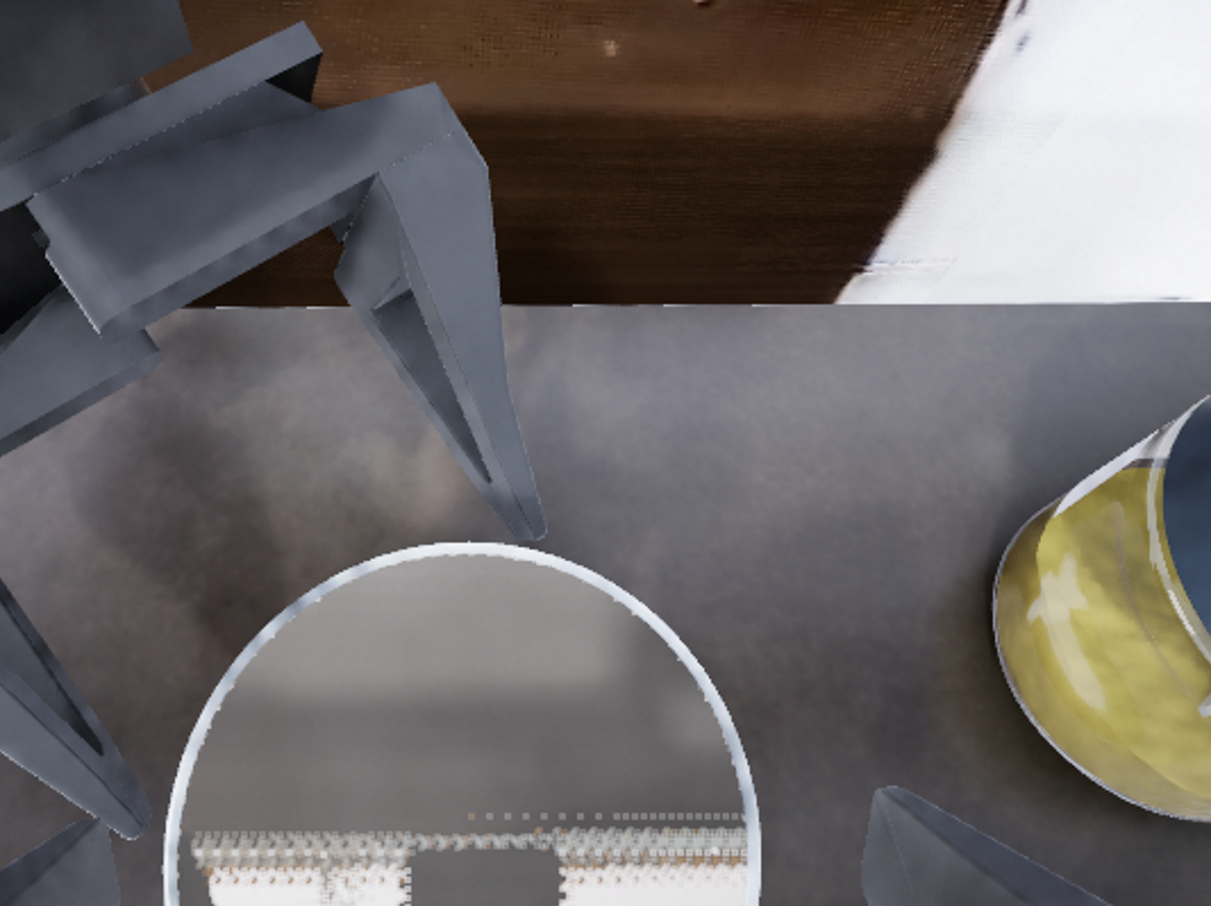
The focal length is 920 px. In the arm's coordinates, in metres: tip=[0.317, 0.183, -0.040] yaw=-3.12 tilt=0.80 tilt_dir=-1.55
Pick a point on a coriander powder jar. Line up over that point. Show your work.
Coriander powder jar: at (1089, 602)
Going straight down, the gripper lands at: (490, 850)
Gap right in the image ≈ 0.137 m
Gap up in the image ≈ 0.051 m
Image right, in the arm's axes = (cos(yaw), sin(yaw)) = (cos(-3.12), sin(-3.12)) = (-1.000, -0.022)
Image up, in the arm's axes = (-sin(yaw), cos(yaw)) = (0.022, -1.000)
Move = gap right × image right + gap up × image up = 0.137 × (-1.000, -0.022) + 0.051 × (0.022, -1.000) = (-0.136, -0.054) m
Goal = tip + move = (0.317, 0.183) + (-0.136, -0.054) = (0.181, 0.129) m
Distance to move = √((-0.136)² + (-0.054)²) = 0.146 m
Lined up before the move (within 0.02 m)? 0.146 ≥ 0.02, so no
